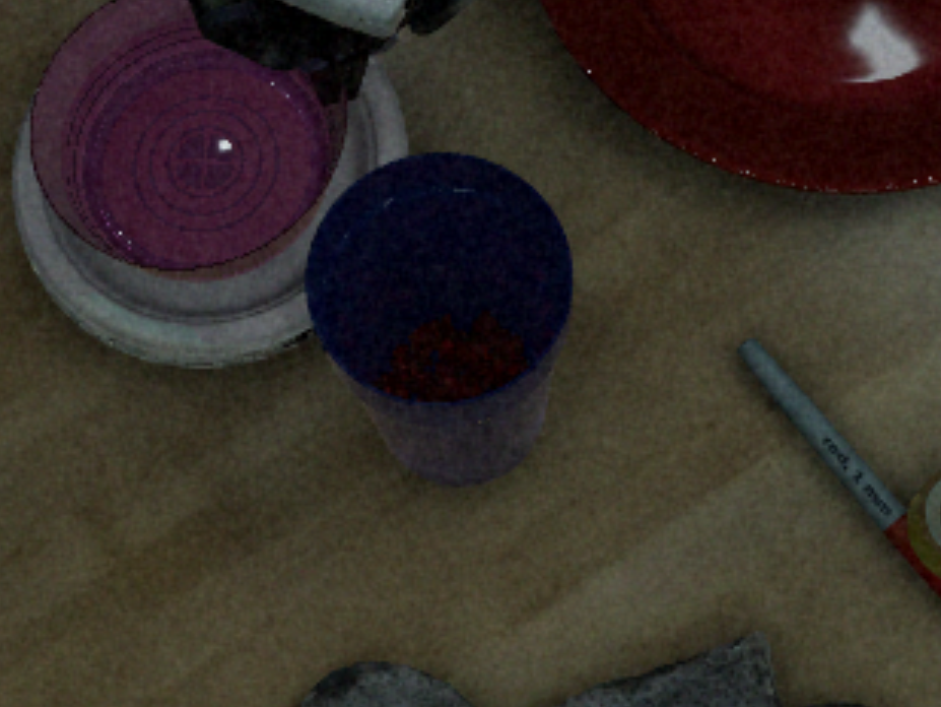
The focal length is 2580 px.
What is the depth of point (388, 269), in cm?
92.5
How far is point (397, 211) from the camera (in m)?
0.890
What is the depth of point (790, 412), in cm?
96.4
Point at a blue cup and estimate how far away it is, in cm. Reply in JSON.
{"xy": [397, 230], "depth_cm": 90.3}
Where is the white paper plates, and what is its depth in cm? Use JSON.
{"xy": [114, 330], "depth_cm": 97.5}
